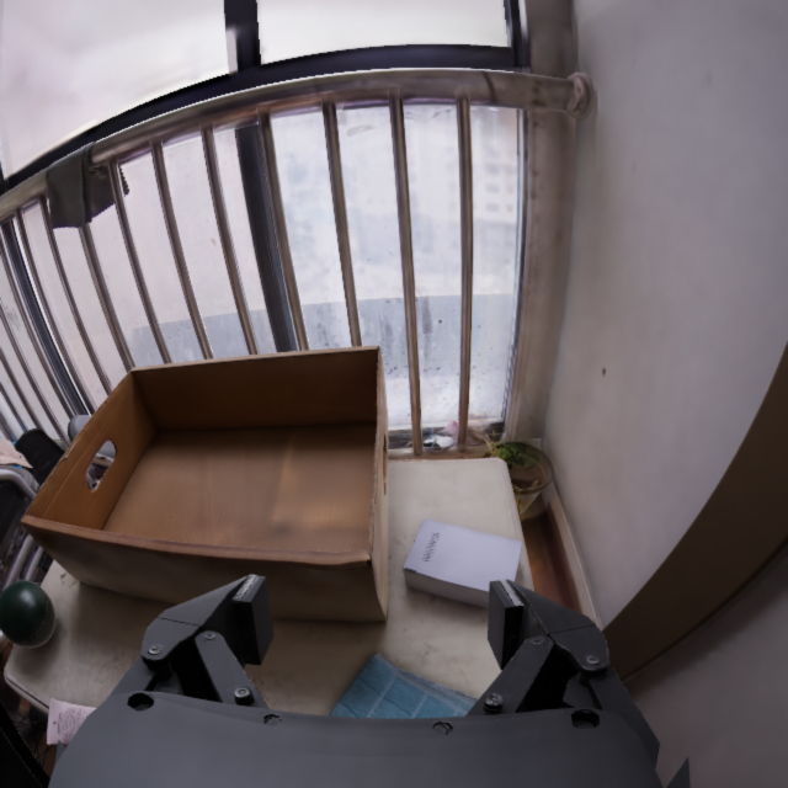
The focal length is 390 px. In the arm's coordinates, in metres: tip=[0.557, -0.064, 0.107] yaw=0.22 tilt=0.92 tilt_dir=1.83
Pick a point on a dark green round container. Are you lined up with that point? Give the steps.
Dark green round container: at (36, 642)
Going straight down, the gripper lands at: (401, 685)
Error right in the image: about -0.359 m
Error up in the image: about -0.035 m (as if seen from straight overhead; perspective puts the point's pixel above the landing spot)
Image right, in the arm's axes = (cos(yaw), sin(yaw)) = (cos(0.22), sin(0.22)) = (0.976, 0.218)
Image up, in the arm's axes = (-sin(yaw), cos(yaw)) = (-0.218, 0.976)
Move = error right * image right + error up * image up = -0.359 * (0.976, 0.218) + (-0.035) * (-0.218, 0.976) = (-0.343, -0.112) m
Target = tip + move = (0.557, -0.064) + (-0.343, -0.112) = (0.214, -0.176) m
Length of the move = sqrt((-0.343)^2 + (-0.112)^2) = 0.361 m
Lined up (within 0.02 m)? 0.361 >= 0.02, so no
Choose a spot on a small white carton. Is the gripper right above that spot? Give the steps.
Small white carton: at (458, 571)
Going straight down, the gripper lands at: (401, 685)
Error right in the image: about 0.048 m
Error up in the image: about 0.088 m
Image right, in the arm's axes = (cos(yaw), sin(yaw)) = (cos(0.22), sin(0.22)) = (0.976, 0.218)
Image up, in the arm's axes = (-sin(yaw), cos(yaw)) = (-0.218, 0.976)
Move = error right * image right + error up * image up = 0.048 * (0.976, 0.218) + 0.088 * (-0.218, 0.976) = (0.028, 0.096) m
Target = tip + move = (0.557, -0.064) + (0.028, 0.096) = (0.585, 0.032) m
Length of the move = sqrt(0.028^2 + 0.096^2) = 0.100 m
Lined up (within 0.02 m)? 0.100 >= 0.02, so no
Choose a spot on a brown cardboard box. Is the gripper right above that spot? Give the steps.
Brown cardboard box: at (250, 505)
Going straight down, the gripper lands at: (401, 685)
Error right in the image: about -0.161 m
Error up in the image: about 0.184 m
Image right, in the arm's axes = (cos(yaw), sin(yaw)) = (cos(0.22), sin(0.22)) = (0.976, 0.218)
Image up, in the arm's axes = (-sin(yaw), cos(yaw)) = (-0.218, 0.976)
Move = error right * image right + error up * image up = -0.161 * (0.976, 0.218) + 0.184 * (-0.218, 0.976) = (-0.197, 0.144) m
Target = tip + move = (0.557, -0.064) + (-0.197, 0.144) = (0.360, 0.080) m
Length of the move = sqrt((-0.197)^2 + 0.144^2) = 0.244 m
Lined up (within 0.02 m)? 0.244 >= 0.02, so no
